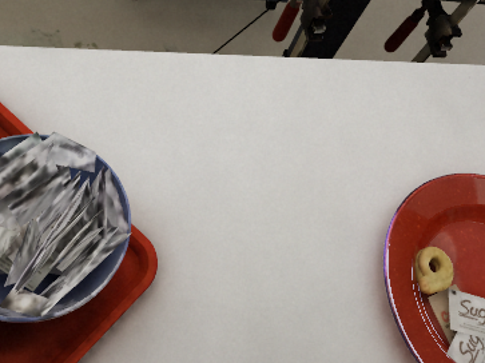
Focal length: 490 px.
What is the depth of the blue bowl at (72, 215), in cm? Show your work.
True size ≈ 15.1 cm
Edge pixels: (21, 134), (39, 321)
Size in pixels = √((39 - 21)² + (321 - 134)²) = 188 px
Depth = focal length · true size / size in pixels = 490 · 15.1 / 188 = 39.4 cm
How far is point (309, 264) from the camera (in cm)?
48.3
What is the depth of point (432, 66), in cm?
63.0
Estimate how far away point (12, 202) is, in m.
0.38
